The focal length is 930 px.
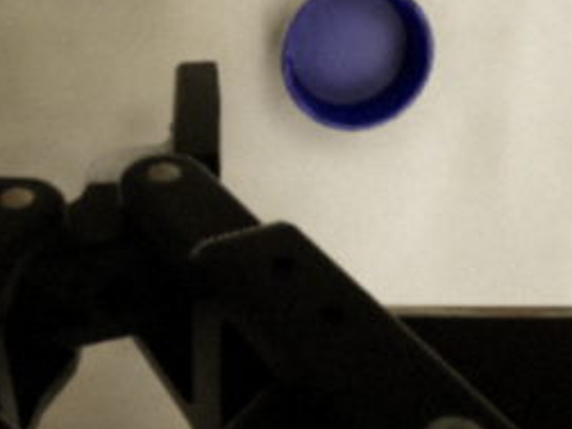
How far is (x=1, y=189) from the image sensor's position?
0.113m

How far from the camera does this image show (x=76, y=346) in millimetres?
120

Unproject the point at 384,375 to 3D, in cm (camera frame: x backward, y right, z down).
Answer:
(-8.1, 0.8, 1.4)

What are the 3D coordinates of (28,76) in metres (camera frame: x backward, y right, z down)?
(-0.197, -0.056, -0.030)

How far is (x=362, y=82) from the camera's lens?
20.1cm

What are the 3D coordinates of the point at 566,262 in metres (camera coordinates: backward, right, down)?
(-0.219, 0.064, 0.011)

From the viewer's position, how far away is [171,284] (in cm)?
12.1

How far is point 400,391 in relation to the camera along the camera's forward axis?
8.0 cm

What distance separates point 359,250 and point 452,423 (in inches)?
5.46

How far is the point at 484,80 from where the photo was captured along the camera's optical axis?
0.205m

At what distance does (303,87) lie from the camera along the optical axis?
20.0 centimetres

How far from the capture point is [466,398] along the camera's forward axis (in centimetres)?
7.9

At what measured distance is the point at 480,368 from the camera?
9.3cm
